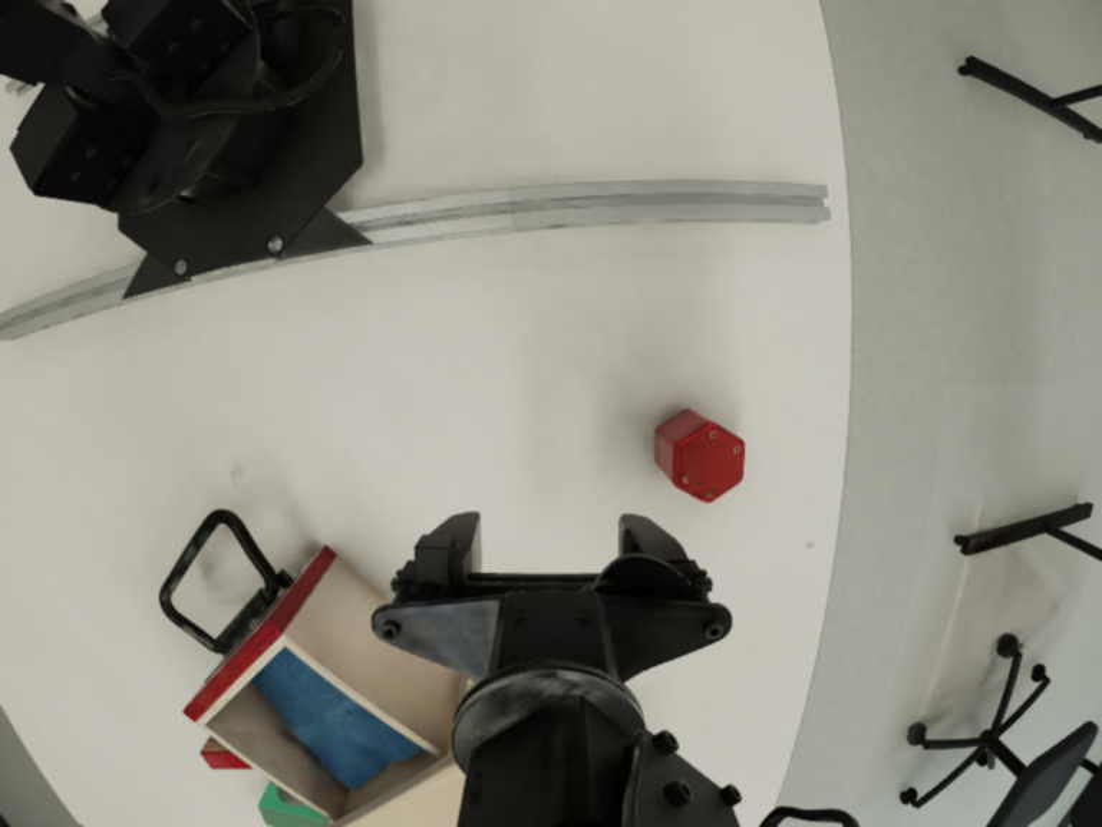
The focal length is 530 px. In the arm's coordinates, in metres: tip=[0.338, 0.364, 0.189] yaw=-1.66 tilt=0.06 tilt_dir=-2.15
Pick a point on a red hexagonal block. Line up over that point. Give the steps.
Red hexagonal block: pixel (703, 444)
Spot straight below the gripper: (541, 471)
Offset right in the image ≈ 0.078 m
Offset up in the image ≈ 0.025 m
Image right, in the arm's axes = (cos(yaw), sin(yaw)) = (cos(-1.66), sin(-1.66)) = (-0.089, -0.996)
Image up, in the arm's axes = (-sin(yaw), cos(yaw)) = (0.996, -0.089)
Move = offset right · image right + offset up · image up = 0.078 · (-0.089, -0.996) + 0.025 · (0.996, -0.089) = (0.018, -0.080) m
Goal = tip + move = (0.338, 0.364) + (0.018, -0.080) = (0.356, 0.284) m
Length of the move = √(0.018² + (-0.080)²) = 0.082 m
Lined up already (within 0.02 m)? 0.082 ≥ 0.02, so no
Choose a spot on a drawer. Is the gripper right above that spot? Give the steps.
Drawer: pixel (372, 672)
Spot straight below the gripper: (541, 471)
Offset right in the image ≈ -0.091 m
Offset up in the image ≈ -0.089 m
Image right, in the arm's axes = (cos(yaw), sin(yaw)) = (cos(-1.66), sin(-1.66)) = (-0.089, -0.996)
Image up, in the arm's axes = (-sin(yaw), cos(yaw)) = (0.996, -0.089)
Move = offset right · image right + offset up · image up = -0.091 · (-0.089, -0.996) + (-0.089) · (0.996, -0.089) = (-0.081, 0.099) m
Goal = tip + move = (0.338, 0.364) + (-0.081, 0.099) = (0.257, 0.463) m
Length of the move = √((-0.081)² + 0.099²) = 0.128 m
Lined up (within 0.02 m)? 0.128 ≥ 0.02, so no
